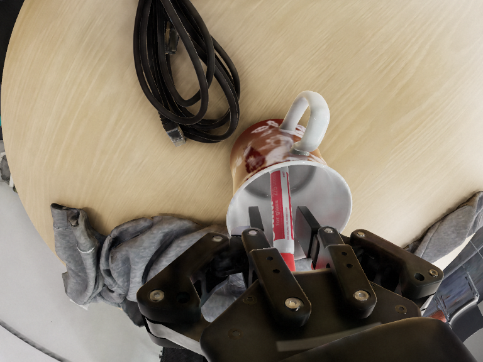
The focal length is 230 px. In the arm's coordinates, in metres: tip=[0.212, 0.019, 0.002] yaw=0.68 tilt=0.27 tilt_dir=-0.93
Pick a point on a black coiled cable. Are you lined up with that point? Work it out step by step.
Black coiled cable: at (151, 29)
Going straight down, the gripper lands at: (265, 166)
Offset right in the picture ≈ -0.104 m
Offset up in the picture ≈ 0.133 m
Picture right, in the arm's axes = (cos(yaw), sin(yaw)) = (cos(0.68), sin(0.68)) = (0.778, 0.629)
Picture up, in the arm's axes = (-sin(yaw), cos(yaw)) = (-0.629, 0.778)
Move = offset right × picture right + offset up × picture up = -0.104 × (0.778, 0.629) + 0.133 × (-0.629, 0.778) = (-0.165, 0.038) m
New position = tip + move = (0.212, 0.019) + (-0.165, 0.038) = (0.047, 0.057) m
Distance to move = √((-0.165)² + 0.038²) = 0.169 m
Lined up (within 0.02 m)? 0.169 ≥ 0.02, so no
